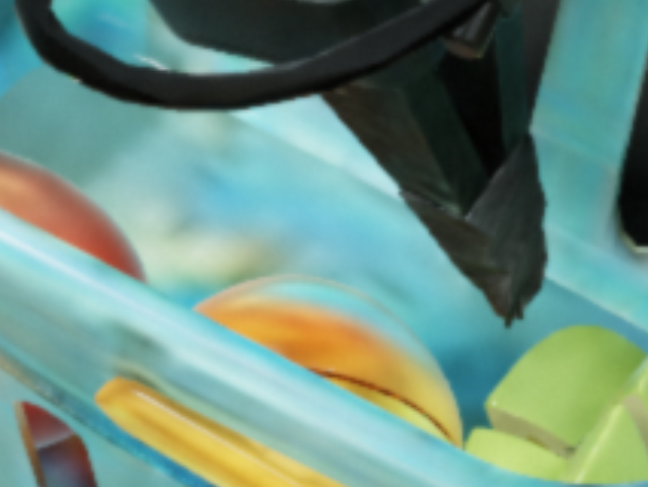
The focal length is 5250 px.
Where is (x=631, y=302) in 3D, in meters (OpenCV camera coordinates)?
(0.054, 0.010, 0.928)

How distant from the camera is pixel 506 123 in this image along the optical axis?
0.873m

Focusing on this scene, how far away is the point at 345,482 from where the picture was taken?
2.452 ft

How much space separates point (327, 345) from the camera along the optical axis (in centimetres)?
84.7

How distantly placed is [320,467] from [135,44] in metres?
0.228

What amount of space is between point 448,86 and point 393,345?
0.159 feet

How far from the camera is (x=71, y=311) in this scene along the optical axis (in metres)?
0.759

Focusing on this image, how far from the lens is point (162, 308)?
29.77 inches

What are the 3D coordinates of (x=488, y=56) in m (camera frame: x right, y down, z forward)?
(0.027, -0.031, 0.869)

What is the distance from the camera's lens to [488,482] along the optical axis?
0.739 metres

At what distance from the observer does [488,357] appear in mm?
920

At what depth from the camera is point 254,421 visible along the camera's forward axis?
0.750m

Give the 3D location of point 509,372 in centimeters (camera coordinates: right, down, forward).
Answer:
(3.1, 2.2, 87.4)

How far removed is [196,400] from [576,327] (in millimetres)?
144

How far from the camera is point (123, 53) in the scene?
963 mm

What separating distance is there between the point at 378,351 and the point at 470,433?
63 mm
